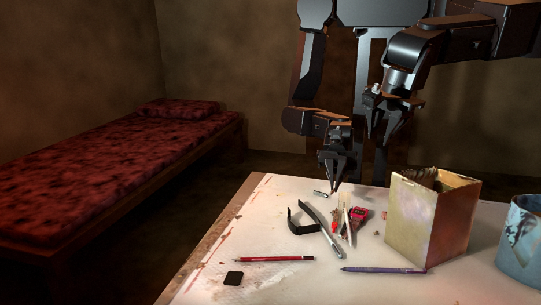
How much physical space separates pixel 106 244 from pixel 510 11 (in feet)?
6.853

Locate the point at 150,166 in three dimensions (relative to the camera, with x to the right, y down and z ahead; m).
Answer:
(-0.637, 0.073, 1.888)

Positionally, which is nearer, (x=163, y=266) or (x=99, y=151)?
(x=163, y=266)

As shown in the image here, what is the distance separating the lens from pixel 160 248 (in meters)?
1.970

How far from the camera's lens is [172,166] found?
2.026m

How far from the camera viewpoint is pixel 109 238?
2.068 meters

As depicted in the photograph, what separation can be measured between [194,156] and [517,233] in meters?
1.855

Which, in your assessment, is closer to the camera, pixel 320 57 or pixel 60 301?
pixel 320 57

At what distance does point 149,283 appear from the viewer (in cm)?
171.4

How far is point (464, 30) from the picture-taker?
64.4 centimetres

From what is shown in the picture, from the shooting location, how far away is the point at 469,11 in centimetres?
87.4

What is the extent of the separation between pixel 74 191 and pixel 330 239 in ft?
4.421

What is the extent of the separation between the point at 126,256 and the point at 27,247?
0.623 m

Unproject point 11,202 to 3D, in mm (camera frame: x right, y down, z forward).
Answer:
(-1127, 216, 1548)

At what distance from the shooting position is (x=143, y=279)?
5.702ft

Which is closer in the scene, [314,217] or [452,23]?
[452,23]

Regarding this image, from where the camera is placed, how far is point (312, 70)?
1172 millimetres
